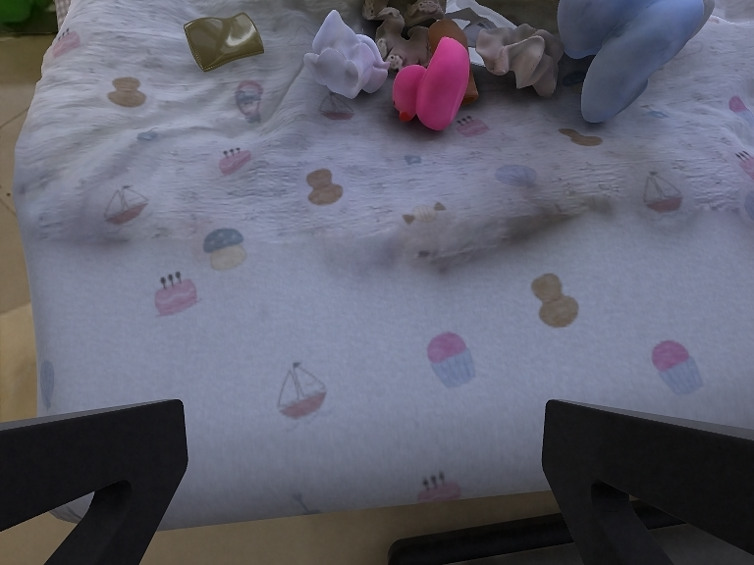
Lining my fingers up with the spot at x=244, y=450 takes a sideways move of 59 mm to the left.
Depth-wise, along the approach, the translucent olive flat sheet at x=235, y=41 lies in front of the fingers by 198 mm.
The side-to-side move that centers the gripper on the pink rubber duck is 39 mm to the right.
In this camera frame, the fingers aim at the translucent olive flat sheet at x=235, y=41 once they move up.
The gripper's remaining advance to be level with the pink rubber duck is 155 mm.
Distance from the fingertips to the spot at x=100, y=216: 203 mm.
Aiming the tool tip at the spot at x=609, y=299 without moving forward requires 119 mm to the right and 5 mm up.
